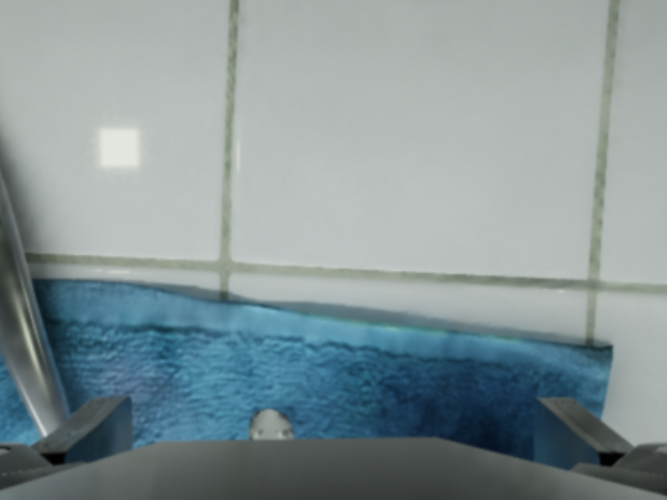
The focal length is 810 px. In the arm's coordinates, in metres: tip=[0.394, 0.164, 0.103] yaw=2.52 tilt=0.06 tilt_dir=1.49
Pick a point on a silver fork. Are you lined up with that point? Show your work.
Silver fork: pixel (31, 355)
Going straight down, the gripper lands at: (328, 349)
Offset right in the image ≈ -0.082 m
Offset up in the image ≈ 0.001 m
Image right, in the arm's axes = (cos(yaw), sin(yaw)) = (cos(2.52), sin(2.52)) = (-0.813, 0.582)
Image up, in the arm's axes = (-sin(yaw), cos(yaw)) = (-0.582, -0.813)
Move = offset right * image right + offset up * image up = -0.082 * (-0.813, 0.582) + 0.001 * (-0.582, -0.813) = (0.066, -0.049) m
Goal = tip + move = (0.394, 0.164) + (0.066, -0.049) = (0.460, 0.115) m
Length of the move = sqrt(0.066^2 + (-0.049)^2) = 0.082 m
Lined up (within 0.02 m)? 0.082 >= 0.02, so no
